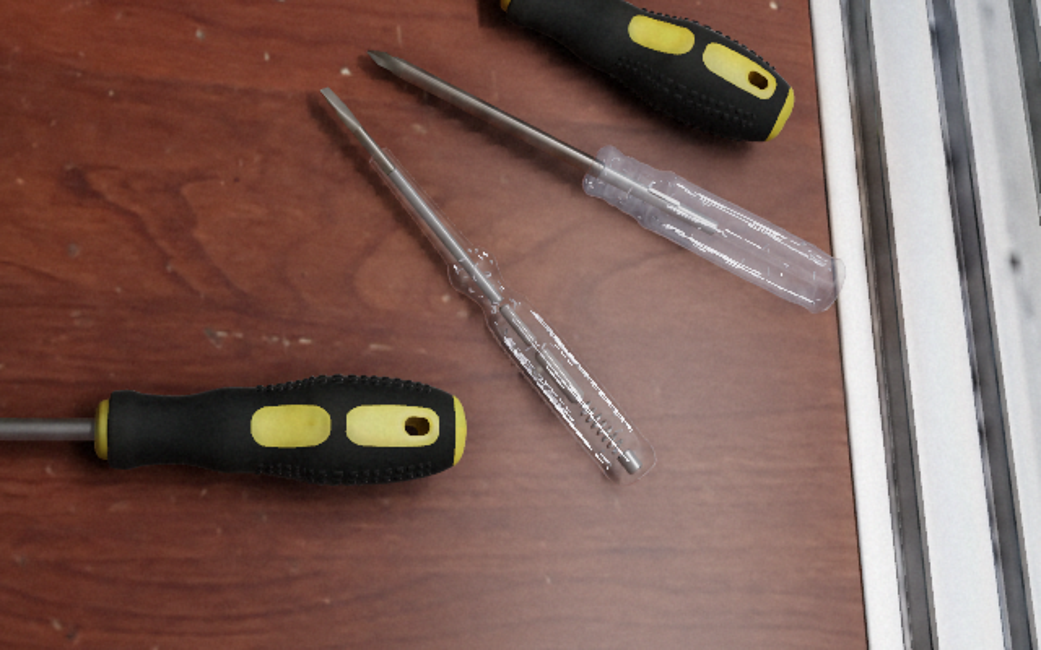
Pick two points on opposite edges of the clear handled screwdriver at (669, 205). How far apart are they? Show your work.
True size: about 14.2 cm
Endpoints: (368, 50), (839, 293)
Size in pixels = sqrt((839 - 368)^2 + (293 - 50)^2) = 530 px
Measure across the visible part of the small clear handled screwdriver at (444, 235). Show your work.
True size: about 13.0 cm
Endpoints: (323, 88), (642, 477)
Size in pixels = sqrt((642 - 323)^2 + (477 - 88)^2) = 503 px
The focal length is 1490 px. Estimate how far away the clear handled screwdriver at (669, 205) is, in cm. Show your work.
Distance from the camera = focal length * true size / size in pixels = 1490 * 14.2 / 530 = 39.9 cm
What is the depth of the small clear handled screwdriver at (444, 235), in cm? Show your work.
Distance from the camera = focal length * true size / size in pixels = 1490 * 13.0 / 503 = 38.5 cm
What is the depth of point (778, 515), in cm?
39.4
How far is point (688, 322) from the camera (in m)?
0.406
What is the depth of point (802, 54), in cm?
44.7
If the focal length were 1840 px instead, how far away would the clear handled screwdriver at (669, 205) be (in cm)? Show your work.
Distance from the camera = focal length * true size / size in pixels = 1840 * 14.2 / 530 = 49.3 cm
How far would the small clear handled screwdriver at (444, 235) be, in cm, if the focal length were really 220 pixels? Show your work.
Distance from the camera = focal length * true size / size in pixels = 220 * 13.0 / 503 = 5.7 cm
